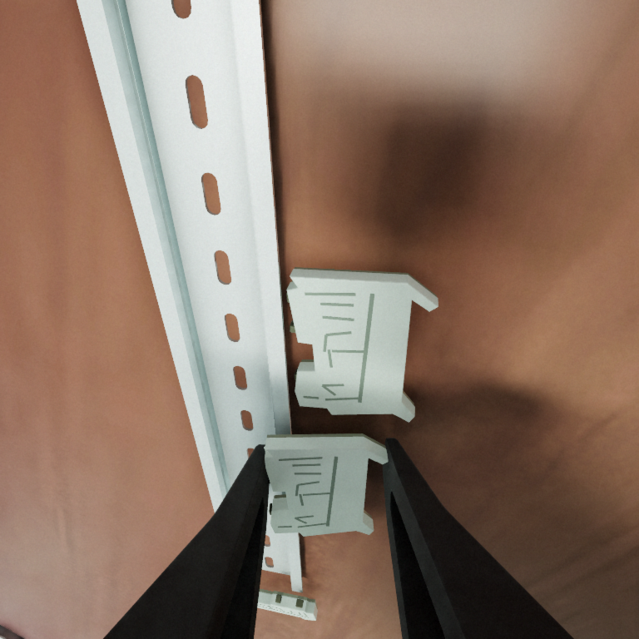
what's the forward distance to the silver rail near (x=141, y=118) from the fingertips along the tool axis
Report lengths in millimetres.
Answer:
13
